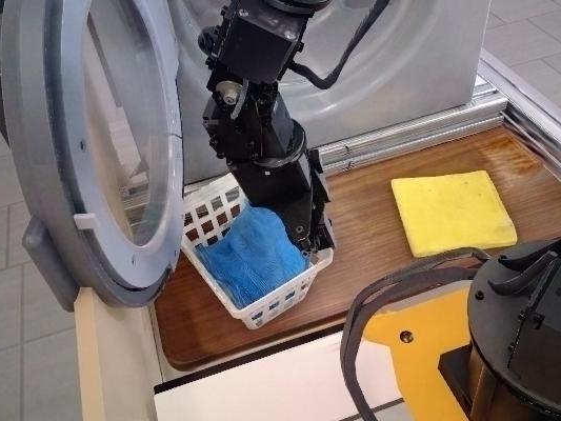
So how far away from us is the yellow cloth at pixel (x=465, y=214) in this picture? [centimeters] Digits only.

56.3

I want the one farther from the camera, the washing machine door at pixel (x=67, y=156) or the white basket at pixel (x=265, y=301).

white basket

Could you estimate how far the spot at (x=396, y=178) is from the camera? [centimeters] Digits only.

61.8

